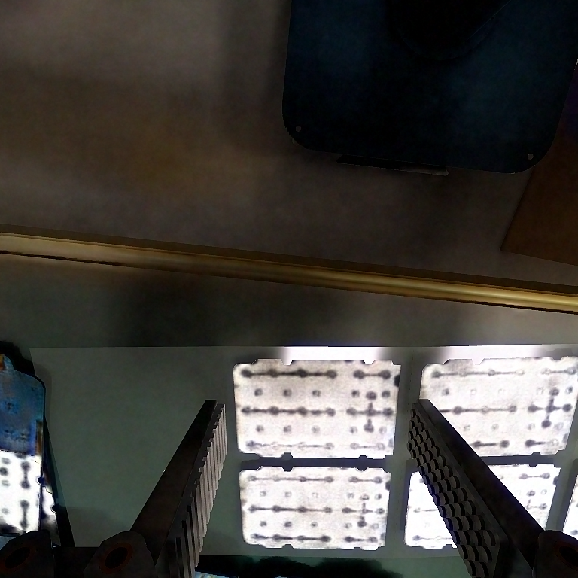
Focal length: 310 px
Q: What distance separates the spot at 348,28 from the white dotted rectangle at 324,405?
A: 0.673 m.
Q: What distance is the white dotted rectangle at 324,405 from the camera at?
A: 0.135 m.
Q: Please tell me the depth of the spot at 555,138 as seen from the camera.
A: 0.802 m.
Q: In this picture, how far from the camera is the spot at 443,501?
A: 0.098 m.
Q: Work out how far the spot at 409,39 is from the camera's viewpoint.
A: 0.554 m.
